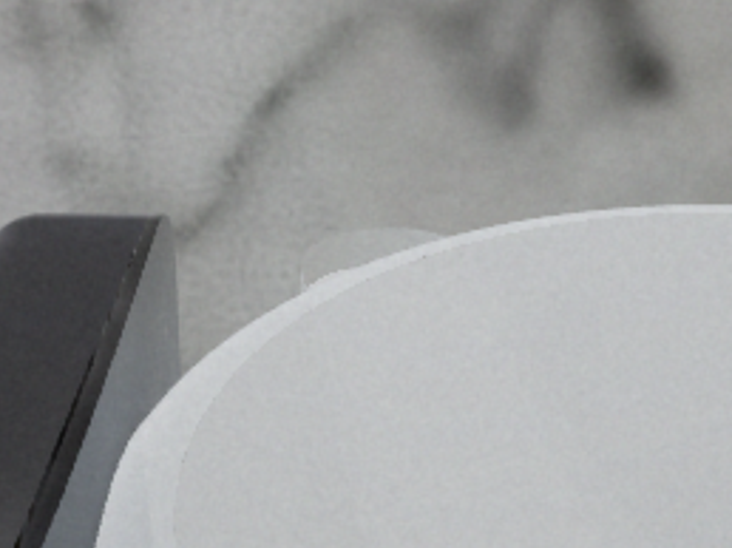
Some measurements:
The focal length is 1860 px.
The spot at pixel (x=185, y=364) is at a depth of 17.7cm.
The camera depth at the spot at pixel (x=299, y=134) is 16.8cm.
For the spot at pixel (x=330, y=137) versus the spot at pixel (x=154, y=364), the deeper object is the spot at pixel (x=330, y=137).
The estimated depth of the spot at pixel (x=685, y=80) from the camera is 16.6cm.
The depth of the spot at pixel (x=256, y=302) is 17.5cm.
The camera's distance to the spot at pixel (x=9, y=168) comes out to 17.0cm.
